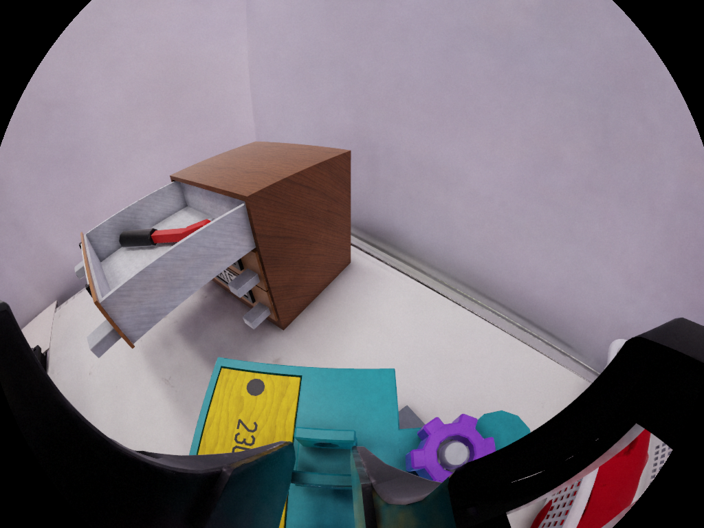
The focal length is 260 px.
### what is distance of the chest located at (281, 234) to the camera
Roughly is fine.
Roughly 0.28 m.

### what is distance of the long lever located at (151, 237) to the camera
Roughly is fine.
Roughly 0.25 m.

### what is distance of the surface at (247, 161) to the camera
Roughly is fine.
Roughly 0.31 m.

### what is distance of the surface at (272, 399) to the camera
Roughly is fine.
Roughly 0.14 m.

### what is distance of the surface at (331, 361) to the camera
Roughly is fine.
Roughly 0.31 m.

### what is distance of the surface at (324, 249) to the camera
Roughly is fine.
Roughly 0.37 m.

